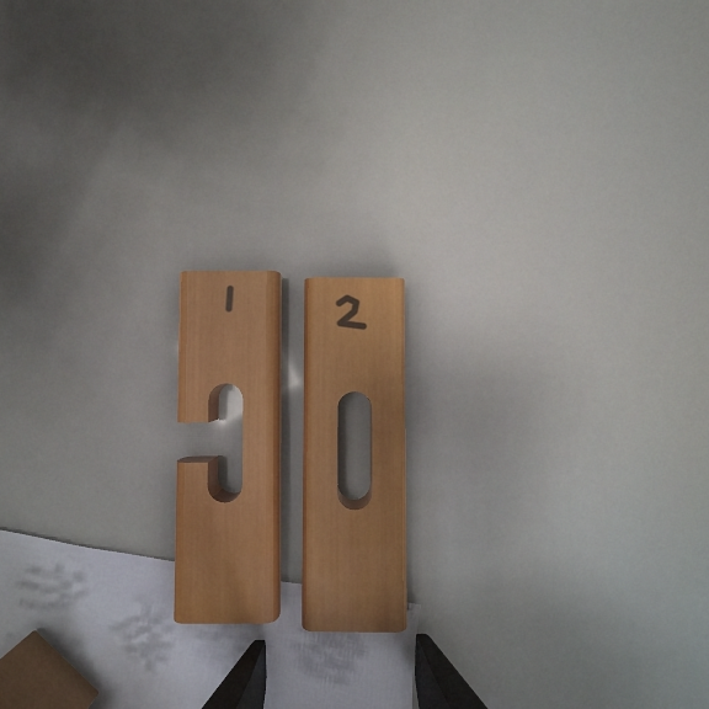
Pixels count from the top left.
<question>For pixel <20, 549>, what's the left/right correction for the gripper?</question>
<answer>90 millimetres to the left.</answer>
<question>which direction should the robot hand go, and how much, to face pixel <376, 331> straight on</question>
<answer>10 millimetres to the right, 88 millimetres up.</answer>
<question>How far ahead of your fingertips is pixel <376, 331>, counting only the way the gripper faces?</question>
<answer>Approximately 10 millimetres.</answer>
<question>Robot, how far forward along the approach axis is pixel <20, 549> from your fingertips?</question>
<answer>Approximately 7 millimetres.</answer>
